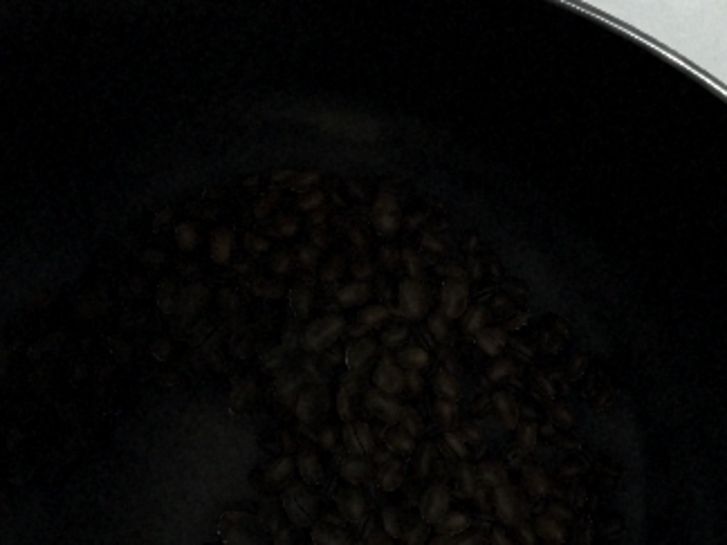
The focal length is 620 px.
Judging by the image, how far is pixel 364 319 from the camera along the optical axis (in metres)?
0.192

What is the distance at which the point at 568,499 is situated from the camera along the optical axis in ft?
0.661

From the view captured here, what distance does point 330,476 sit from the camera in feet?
0.655

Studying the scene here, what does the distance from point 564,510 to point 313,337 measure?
0.296 ft

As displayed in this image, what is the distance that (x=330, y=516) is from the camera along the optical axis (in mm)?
199

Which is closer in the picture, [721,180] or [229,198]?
[721,180]

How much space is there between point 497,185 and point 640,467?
9.7 centimetres

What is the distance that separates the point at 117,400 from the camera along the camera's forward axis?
195 mm

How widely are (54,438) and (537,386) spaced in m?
0.146

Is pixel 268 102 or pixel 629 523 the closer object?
pixel 268 102

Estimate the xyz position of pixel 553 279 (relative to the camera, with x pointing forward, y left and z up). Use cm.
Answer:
(19.8, -5.9, -0.1)

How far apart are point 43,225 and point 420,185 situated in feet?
0.379

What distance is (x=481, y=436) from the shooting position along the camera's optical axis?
0.649 ft

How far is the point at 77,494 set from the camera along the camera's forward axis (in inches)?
7.98

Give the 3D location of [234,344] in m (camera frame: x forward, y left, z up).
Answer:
(0.191, 0.039, -0.020)

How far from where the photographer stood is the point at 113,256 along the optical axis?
19.2 centimetres

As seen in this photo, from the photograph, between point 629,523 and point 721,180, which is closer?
point 721,180

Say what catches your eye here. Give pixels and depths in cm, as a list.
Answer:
- dark beans [351,476]: 19.7 cm
